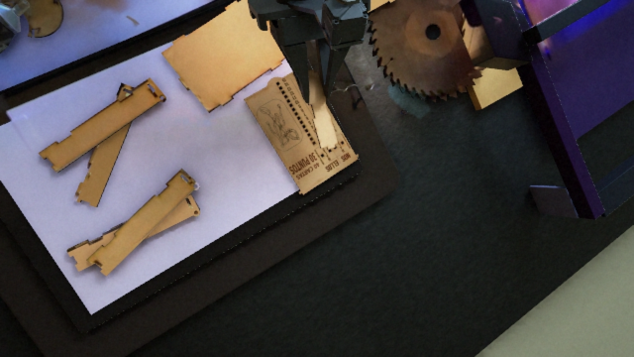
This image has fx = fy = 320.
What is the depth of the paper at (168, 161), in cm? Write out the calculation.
Physical size ≈ 21.8 cm
Edges: (111, 66), (215, 239)
Size in pixels = sqrt((215 - 111)^2 + (239 - 66)^2) = 202 px
Distance = focal length * physical size / size in pixels = 320 * 21.8 / 202 = 34.5 cm
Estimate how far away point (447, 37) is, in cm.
45.5
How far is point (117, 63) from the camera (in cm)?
34.1
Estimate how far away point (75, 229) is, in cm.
33.3
